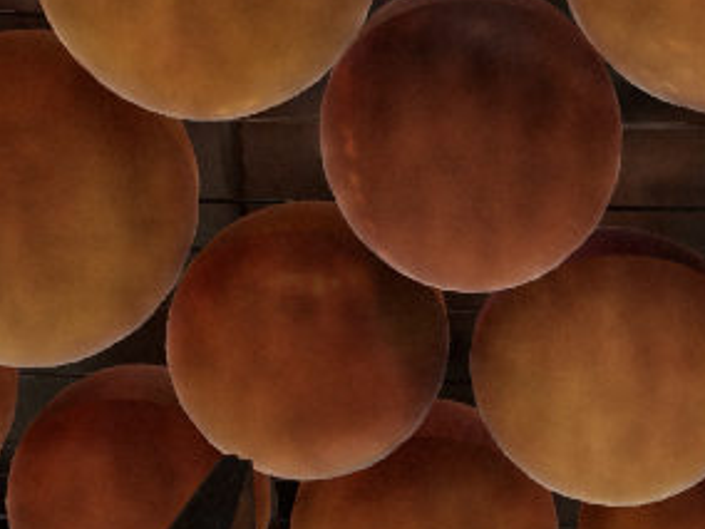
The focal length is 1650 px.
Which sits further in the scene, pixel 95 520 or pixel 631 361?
pixel 95 520

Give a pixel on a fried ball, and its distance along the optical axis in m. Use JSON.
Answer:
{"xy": [428, 180], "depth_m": 0.180}

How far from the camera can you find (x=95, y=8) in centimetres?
16.6

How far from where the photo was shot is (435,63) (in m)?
0.179

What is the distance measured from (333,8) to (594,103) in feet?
0.111

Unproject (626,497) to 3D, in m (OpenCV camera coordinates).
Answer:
(0.035, 0.030, 0.211)

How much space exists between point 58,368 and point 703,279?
0.350 feet

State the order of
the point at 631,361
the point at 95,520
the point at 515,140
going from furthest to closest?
the point at 95,520 > the point at 631,361 > the point at 515,140

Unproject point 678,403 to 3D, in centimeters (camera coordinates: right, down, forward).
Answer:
(4.0, 1.7, 20.1)

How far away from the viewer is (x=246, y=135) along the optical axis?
22.9cm

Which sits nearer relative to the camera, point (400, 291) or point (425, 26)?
point (425, 26)

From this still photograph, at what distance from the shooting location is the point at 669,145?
8.89 inches

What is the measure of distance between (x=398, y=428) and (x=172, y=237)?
0.128 feet

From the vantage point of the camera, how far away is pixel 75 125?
18.4cm

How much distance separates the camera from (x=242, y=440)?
0.208m

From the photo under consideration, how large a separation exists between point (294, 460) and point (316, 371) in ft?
0.046

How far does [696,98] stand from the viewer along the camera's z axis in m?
0.170

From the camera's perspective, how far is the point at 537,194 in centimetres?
18.0
